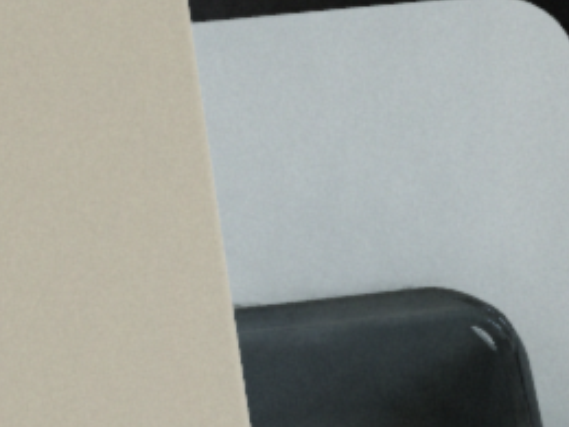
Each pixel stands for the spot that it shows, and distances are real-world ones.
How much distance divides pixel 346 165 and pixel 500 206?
5.5 centimetres

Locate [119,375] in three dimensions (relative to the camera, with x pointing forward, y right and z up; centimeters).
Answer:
(35.9, -2.5, -2.5)

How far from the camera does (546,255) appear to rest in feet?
2.687

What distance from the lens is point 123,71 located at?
384 mm

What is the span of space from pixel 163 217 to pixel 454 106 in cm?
48.1

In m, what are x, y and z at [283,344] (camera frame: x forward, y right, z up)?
(0.801, 0.000, -0.044)

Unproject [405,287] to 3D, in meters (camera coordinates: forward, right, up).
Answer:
(0.811, 0.041, -0.025)

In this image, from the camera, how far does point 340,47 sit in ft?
2.801

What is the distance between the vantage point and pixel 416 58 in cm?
85.3

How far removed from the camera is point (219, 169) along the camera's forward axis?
2.720 feet

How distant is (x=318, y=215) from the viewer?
82.3cm

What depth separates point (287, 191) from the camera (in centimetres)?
82.6

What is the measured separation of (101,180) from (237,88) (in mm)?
472

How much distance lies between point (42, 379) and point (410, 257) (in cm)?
46.5

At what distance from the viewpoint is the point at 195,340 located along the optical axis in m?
0.363

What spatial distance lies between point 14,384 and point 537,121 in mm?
505

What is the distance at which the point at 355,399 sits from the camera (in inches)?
32.73
